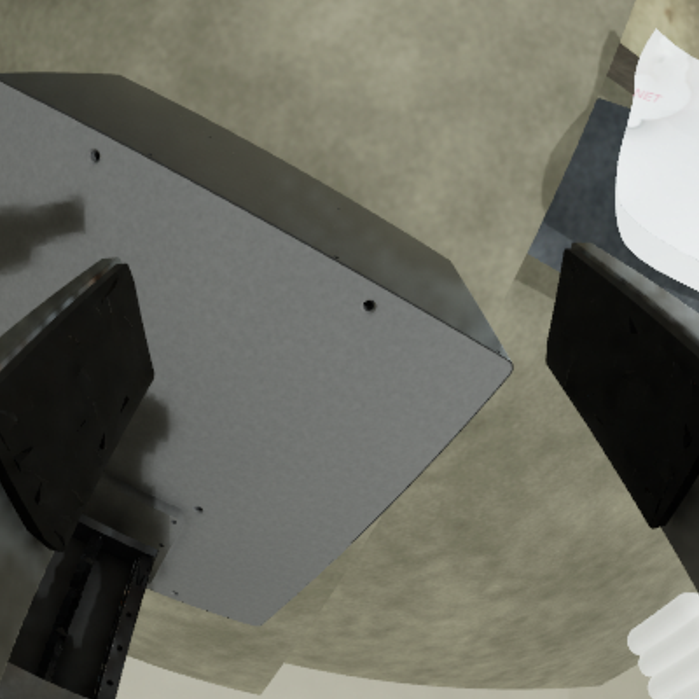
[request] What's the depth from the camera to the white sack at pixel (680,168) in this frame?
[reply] 0.456 meters
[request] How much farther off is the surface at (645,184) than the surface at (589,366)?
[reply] 0.425 meters
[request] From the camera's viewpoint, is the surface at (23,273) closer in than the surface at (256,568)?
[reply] yes
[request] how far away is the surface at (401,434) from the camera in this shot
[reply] 0.433 meters
